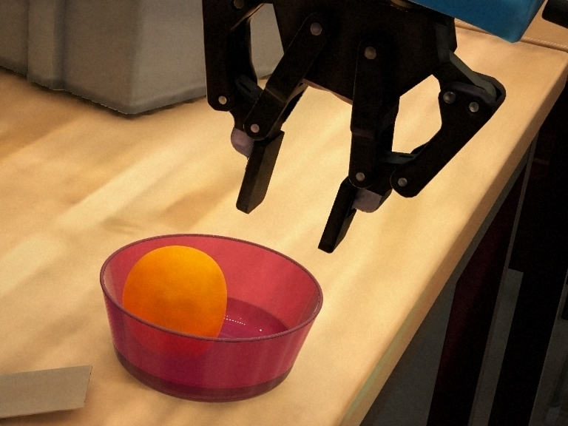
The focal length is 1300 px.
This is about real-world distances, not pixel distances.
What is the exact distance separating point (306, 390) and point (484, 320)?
2.628 feet

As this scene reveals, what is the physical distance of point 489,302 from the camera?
145.8 cm

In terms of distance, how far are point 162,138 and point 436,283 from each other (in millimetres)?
255

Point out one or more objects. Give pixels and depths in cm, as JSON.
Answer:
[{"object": "cardboard strip", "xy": [49, 398], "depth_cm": 63.7}]

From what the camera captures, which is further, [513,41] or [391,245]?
[391,245]

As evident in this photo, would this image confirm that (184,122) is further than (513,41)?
Yes

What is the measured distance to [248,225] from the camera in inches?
34.55

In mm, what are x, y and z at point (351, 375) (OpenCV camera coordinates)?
(37, 90, 718)

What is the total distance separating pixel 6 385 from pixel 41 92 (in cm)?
45.0

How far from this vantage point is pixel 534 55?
136.0 centimetres

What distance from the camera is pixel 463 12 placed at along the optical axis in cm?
43.2

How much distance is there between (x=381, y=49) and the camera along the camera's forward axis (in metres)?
0.533

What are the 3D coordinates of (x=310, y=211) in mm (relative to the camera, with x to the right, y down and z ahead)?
(18, -1, 913)

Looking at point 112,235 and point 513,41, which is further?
point 112,235

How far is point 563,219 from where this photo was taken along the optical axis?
147.5 centimetres

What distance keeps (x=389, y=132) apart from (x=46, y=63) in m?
0.539

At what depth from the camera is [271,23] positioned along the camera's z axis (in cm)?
114.0

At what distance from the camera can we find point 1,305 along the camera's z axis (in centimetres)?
73.5
